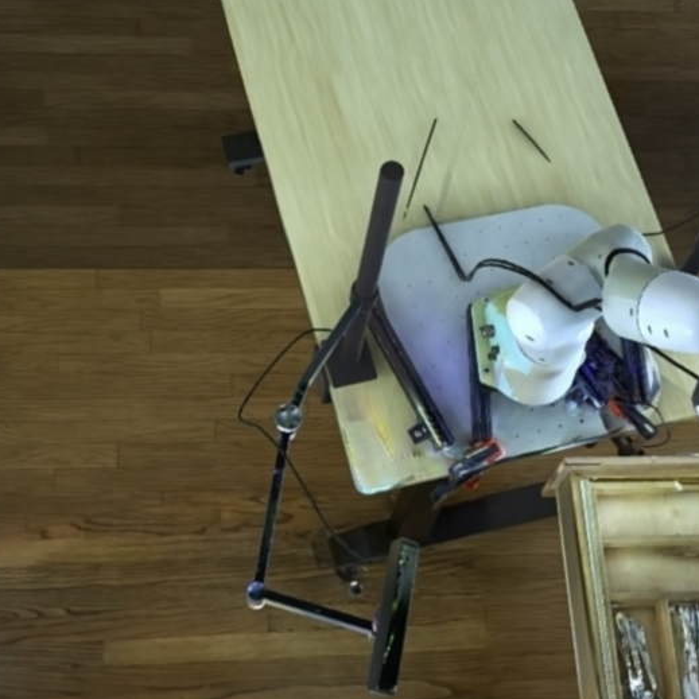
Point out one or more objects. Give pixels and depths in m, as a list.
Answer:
- silver cutlery [687, 614]: 2.270 m

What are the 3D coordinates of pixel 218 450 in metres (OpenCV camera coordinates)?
(-0.304, 0.235, 3.161)

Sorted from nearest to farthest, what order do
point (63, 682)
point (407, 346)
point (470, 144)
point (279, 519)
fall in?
point (407, 346) → point (470, 144) → point (63, 682) → point (279, 519)

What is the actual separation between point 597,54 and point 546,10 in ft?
3.417

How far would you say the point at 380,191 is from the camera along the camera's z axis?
1826 millimetres

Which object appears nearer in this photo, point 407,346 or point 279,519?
point 407,346

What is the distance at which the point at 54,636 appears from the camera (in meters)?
2.958

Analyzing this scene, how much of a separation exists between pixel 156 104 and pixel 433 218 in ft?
4.216

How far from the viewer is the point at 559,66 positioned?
2.672 metres

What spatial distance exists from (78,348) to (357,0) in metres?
1.098

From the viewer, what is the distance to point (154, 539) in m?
3.063

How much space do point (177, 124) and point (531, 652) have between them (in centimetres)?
159.2

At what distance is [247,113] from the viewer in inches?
139.20

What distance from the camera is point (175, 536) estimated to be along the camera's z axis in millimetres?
3070

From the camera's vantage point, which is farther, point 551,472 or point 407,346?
point 551,472

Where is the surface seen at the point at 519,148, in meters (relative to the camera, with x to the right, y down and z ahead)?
(0.325, -0.385, 2.589)

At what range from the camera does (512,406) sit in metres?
2.377

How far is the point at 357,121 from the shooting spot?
8.460 feet
